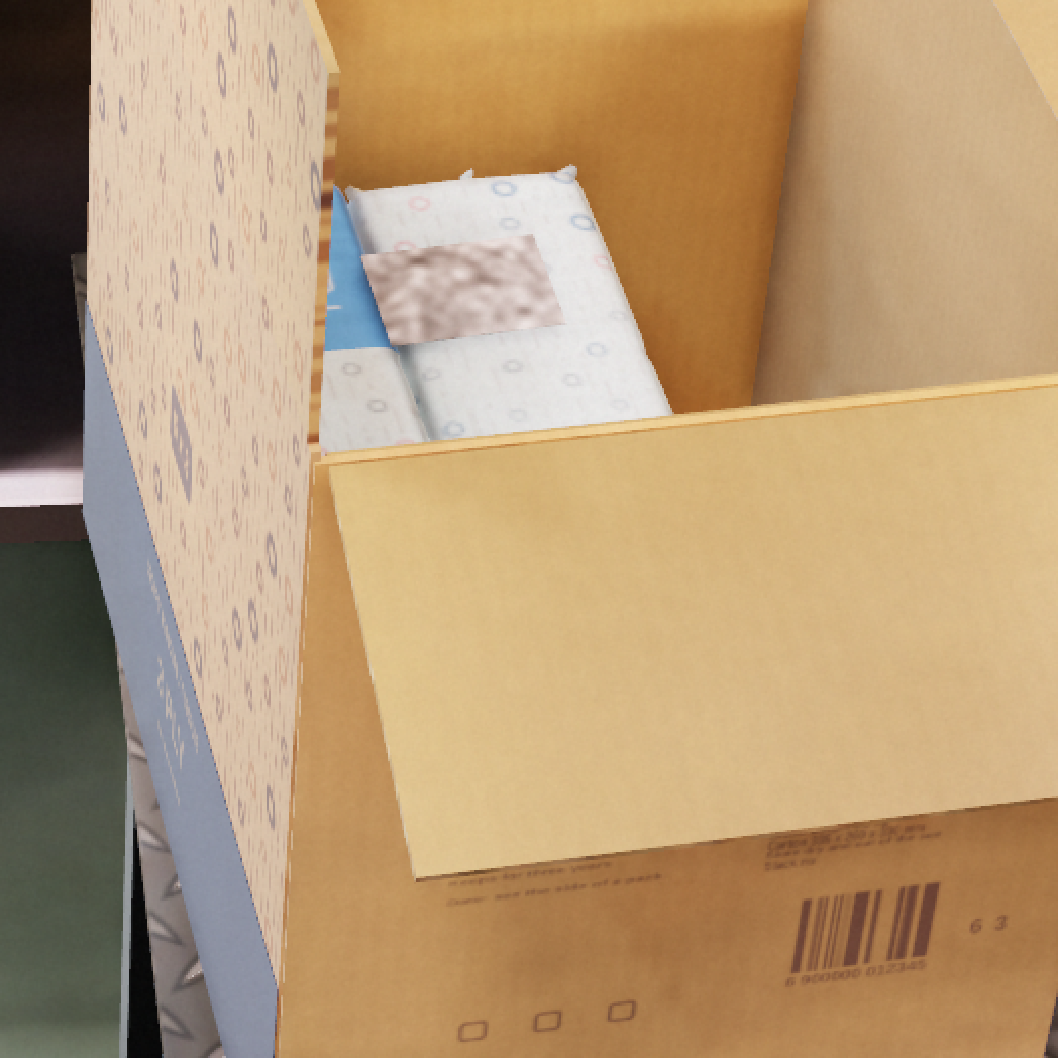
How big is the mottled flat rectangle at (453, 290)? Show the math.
Physical size ≈ 6.2 cm
Edges: (375, 301), (550, 278)
Apparent size = √((550 − 375)² + (301 − 278)²) = 177 px
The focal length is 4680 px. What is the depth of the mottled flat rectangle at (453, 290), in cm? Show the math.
Distance from the camera = focal length × physical size / apparent size = 4680 × 6.2 / 177 = 163.9 cm
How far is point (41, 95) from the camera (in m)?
2.166
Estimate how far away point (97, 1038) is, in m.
2.161
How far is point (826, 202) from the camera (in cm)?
164.6
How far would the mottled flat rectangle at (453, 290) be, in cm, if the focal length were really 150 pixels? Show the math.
Distance from the camera = focal length × physical size / apparent size = 150 × 6.2 / 177 = 5.3 cm
